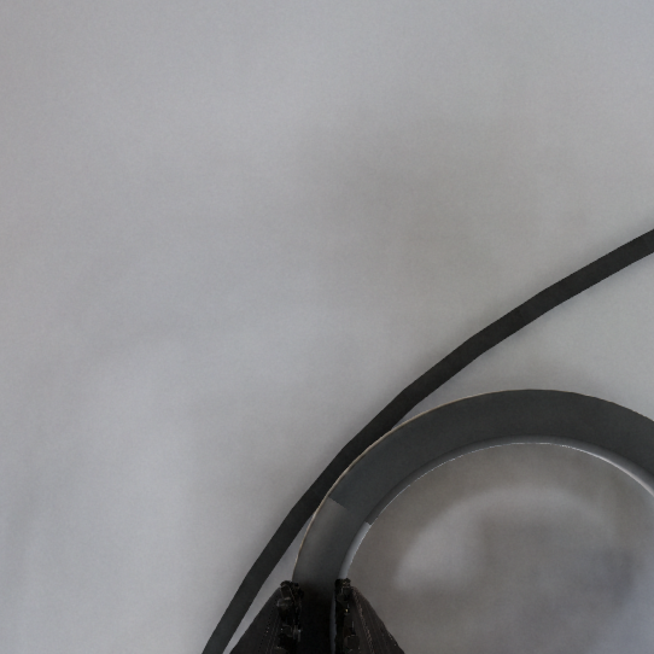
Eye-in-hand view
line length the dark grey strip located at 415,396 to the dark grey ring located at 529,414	3.7 centimeters
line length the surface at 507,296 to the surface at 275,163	6.9 centimeters
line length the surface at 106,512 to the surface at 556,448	12.7 centimeters
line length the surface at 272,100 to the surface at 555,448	11.7 centimeters
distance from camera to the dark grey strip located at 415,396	12.3 centimeters
